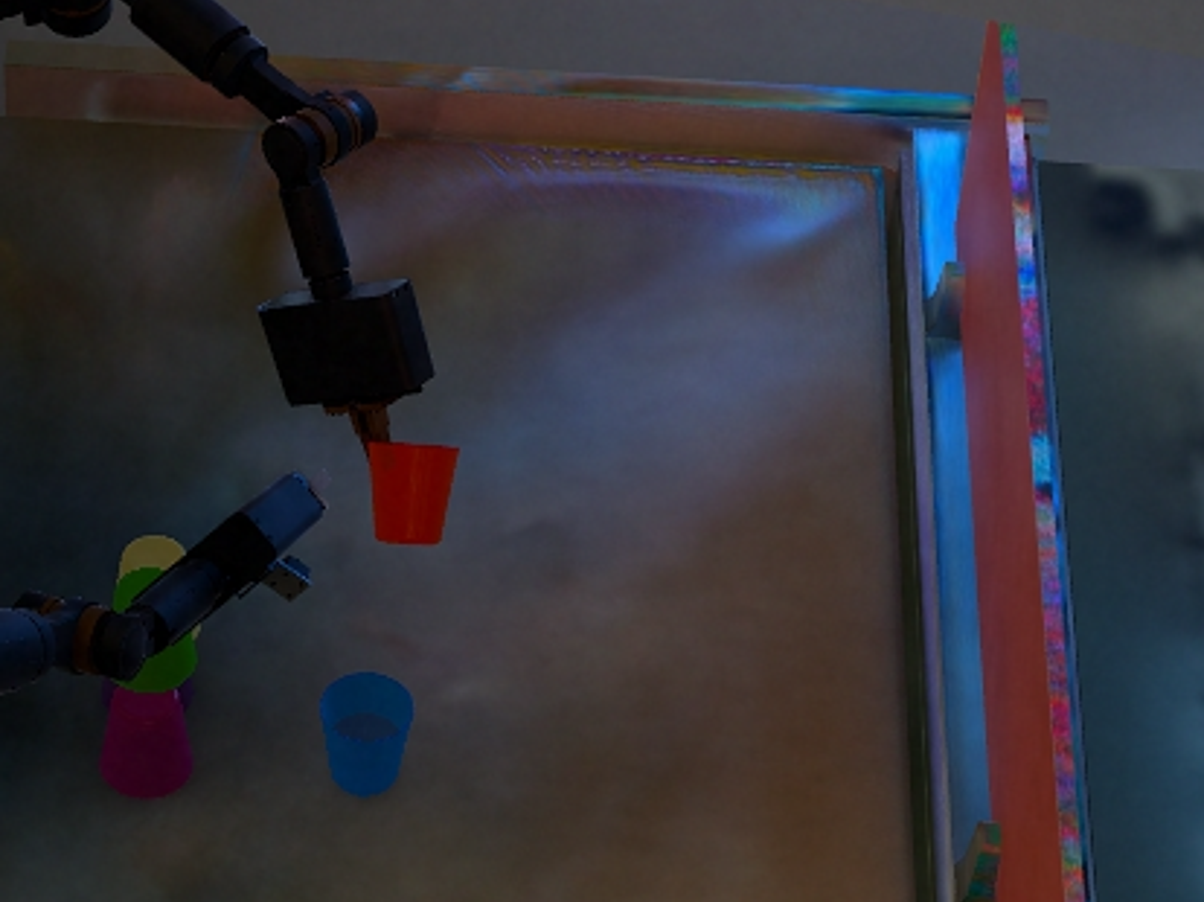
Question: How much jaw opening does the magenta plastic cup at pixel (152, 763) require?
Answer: 7cm

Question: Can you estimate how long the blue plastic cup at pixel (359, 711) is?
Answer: 11cm

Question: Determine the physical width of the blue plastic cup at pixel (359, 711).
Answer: 7cm

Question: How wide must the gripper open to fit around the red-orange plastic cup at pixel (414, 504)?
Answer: 7cm

